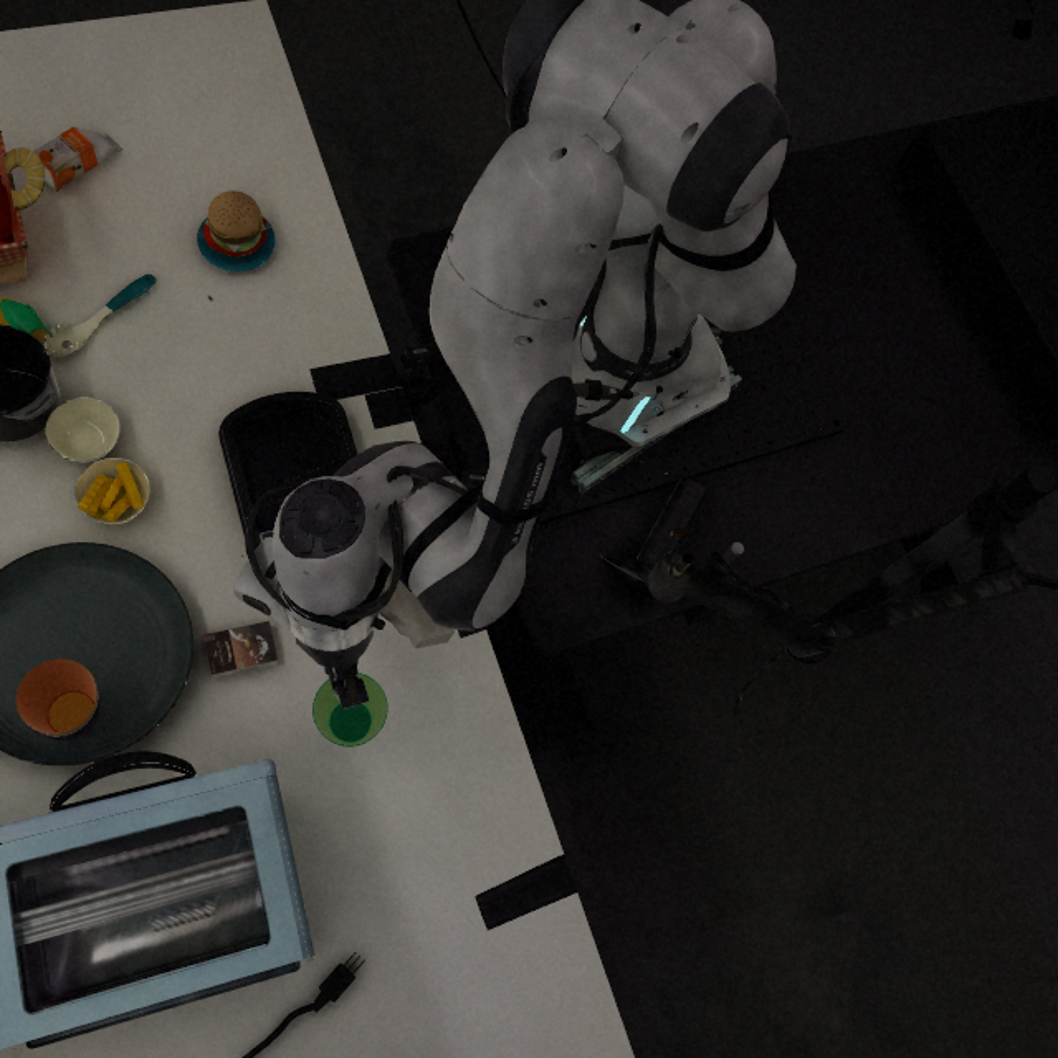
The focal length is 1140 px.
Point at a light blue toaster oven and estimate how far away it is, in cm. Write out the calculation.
Position in the image: (65, 827)
Edge pixels: (105, 757), (159, 1011)
Size in pixels = √((159 - 105)² + (1011 - 757)²) = 260 px
True size ≈ 23.0 cm
Depth = focal length · true size / size in pixels = 1140 · 23.0 / 260 = 100.8 cm
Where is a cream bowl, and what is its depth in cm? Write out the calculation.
Position in the image: (83, 430)
Edge pixels: (67, 459), (97, 400)
Size in pixels = √((97 - 67)² + (459 - 400)²) = 66 px
True size ≈ 7.8 cm
Depth = focal length · true size / size in pixels = 1140 · 7.8 / 66 = 134.7 cm
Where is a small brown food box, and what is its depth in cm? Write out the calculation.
Position in the image: (255, 638)
Edge pixels: (208, 656), (274, 642)
Size in pixels = √((274 - 208)² + (656 - 642)²) = 67 px
True size ≈ 7.3 cm
Depth = focal length · true size / size in pixels = 1140 · 7.3 / 67 = 124.2 cm
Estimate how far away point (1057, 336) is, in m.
1.53
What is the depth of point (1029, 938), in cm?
216.0
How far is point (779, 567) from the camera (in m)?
1.44
